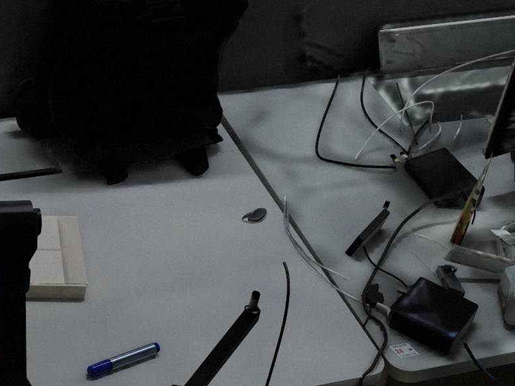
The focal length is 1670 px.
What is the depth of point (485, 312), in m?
2.796
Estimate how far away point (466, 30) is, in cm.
329.1
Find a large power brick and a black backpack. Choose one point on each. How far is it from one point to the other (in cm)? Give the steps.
Large power brick: pixel (418, 318), depth ≈ 270.7 cm
Black backpack: pixel (138, 72), depth ≈ 285.8 cm
Difference across the image ≈ 61.5 cm
Depth difference = 285.8 - 270.7 = 15.1 cm
Distance = sqrt(difference across the image^2 + depth difference^2) = sqrt(61.5^2 + 15.1^2) = 63.3 cm
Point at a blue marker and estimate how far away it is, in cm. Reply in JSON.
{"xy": [134, 353], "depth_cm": 259.4}
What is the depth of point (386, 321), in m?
2.750
